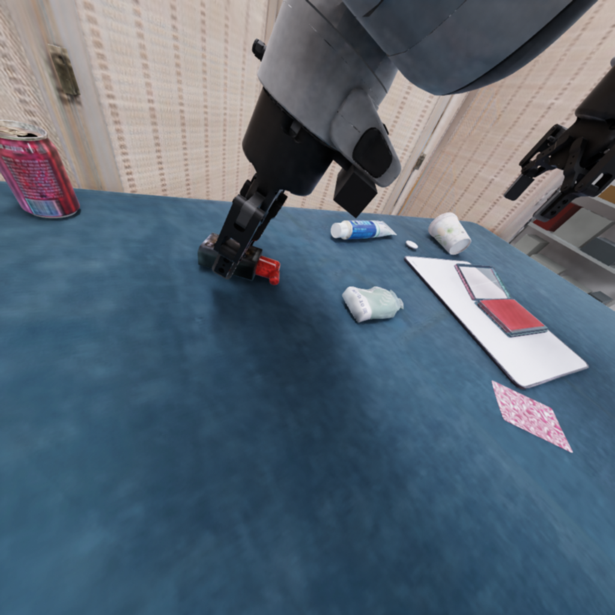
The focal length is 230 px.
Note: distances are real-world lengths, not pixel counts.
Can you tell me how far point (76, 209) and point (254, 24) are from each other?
1.797ft

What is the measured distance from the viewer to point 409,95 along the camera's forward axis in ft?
1.990

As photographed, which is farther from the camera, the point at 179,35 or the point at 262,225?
the point at 179,35

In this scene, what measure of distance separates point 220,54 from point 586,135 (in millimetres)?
617

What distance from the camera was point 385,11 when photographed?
85 mm

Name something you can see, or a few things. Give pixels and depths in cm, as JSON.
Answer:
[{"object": "red soda can", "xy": [48, 191], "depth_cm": 25.7}, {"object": "flat case", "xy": [514, 321], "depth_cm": 40.5}, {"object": "green small packet", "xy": [365, 309], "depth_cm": 29.5}, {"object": "whiteboard", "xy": [544, 357], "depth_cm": 37.1}, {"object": "pink card", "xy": [518, 409], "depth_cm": 28.4}, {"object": "white paper cup", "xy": [450, 241], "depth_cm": 56.0}]

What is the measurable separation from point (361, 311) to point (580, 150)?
1.166 ft

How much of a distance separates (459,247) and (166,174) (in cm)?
68.1

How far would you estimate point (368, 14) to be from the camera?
9.1cm

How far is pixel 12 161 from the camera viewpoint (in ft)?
0.750

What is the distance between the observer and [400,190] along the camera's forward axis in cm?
76.2

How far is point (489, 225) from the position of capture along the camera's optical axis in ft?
2.904

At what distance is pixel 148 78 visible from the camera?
354mm

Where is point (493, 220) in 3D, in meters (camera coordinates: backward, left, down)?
(-0.871, -0.712, -0.331)

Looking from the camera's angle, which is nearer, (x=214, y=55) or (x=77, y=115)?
(x=77, y=115)

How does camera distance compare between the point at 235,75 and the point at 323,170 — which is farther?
the point at 235,75

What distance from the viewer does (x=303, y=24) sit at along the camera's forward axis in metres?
0.132

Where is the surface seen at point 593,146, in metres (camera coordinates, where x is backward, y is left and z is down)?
(-0.290, -0.363, -0.204)
